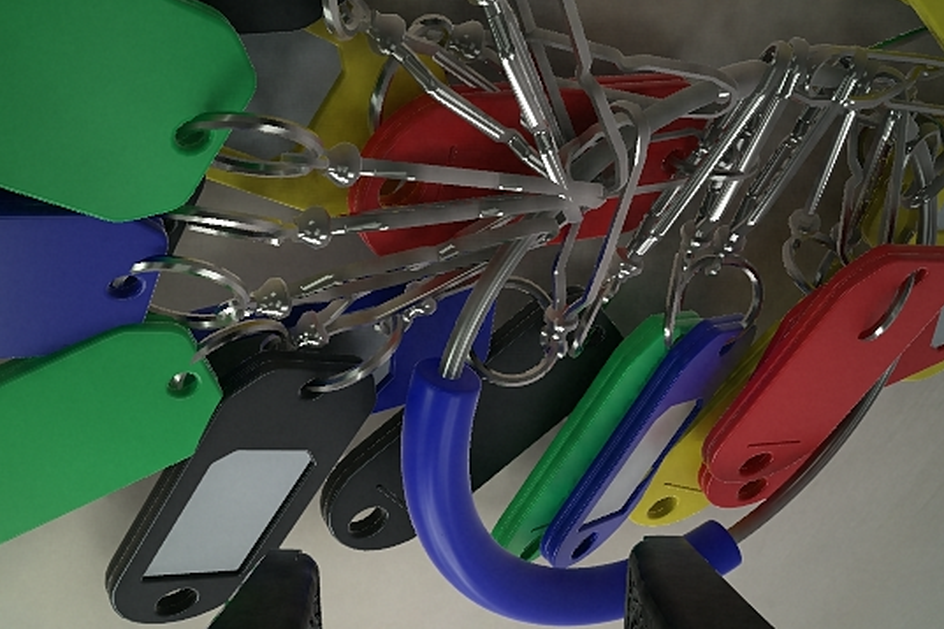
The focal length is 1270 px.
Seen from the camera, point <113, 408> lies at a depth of 134 millimetres.
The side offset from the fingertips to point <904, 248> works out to 56 millimetres to the right.
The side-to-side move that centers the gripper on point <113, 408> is 38 millimetres to the left.
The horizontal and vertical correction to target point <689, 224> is 29 millimetres to the right and 24 millimetres up.
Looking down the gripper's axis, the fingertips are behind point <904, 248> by 50 millimetres.
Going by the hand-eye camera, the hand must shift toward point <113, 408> up.
